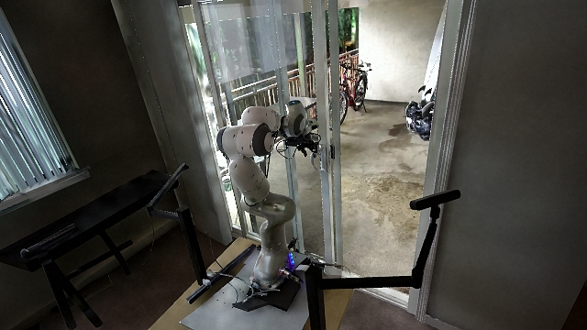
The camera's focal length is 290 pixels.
- relative depth pixel (580,287) wrt pixel (521,57): 0.23m
- camera depth of pixel (210,204): 2.51m
- estimated depth of pixel (492,307): 1.57m
- pixel (22,52) depth from viewpoint: 1.85m
- farther of pixel (196,97) and pixel (461,271): pixel (196,97)
